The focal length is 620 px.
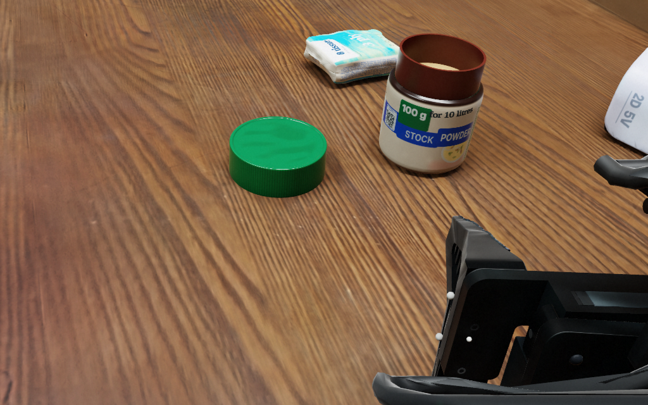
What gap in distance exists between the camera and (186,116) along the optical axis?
487 mm

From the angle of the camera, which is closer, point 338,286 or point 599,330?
point 599,330

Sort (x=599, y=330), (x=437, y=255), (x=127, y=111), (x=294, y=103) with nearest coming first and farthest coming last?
(x=599, y=330)
(x=437, y=255)
(x=127, y=111)
(x=294, y=103)

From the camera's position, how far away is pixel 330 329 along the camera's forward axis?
33.1 centimetres

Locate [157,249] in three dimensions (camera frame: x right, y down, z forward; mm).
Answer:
(-98, 27, 368)

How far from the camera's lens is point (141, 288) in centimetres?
34.3

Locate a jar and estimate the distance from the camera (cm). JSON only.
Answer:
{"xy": [432, 133], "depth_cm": 42.3}

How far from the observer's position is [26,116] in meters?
0.468

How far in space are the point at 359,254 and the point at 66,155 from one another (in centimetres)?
21.7

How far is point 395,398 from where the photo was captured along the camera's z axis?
0.135m

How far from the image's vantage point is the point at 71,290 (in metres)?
0.337

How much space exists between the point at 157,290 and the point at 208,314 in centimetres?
3.3

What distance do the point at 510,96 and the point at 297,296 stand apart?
0.315 m

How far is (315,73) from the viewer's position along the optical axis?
0.562m

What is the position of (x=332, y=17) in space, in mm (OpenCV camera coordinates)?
(9, -198, 668)

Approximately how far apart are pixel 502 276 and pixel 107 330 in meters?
0.210

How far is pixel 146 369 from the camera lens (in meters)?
0.302

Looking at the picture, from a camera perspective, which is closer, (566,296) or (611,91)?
(566,296)
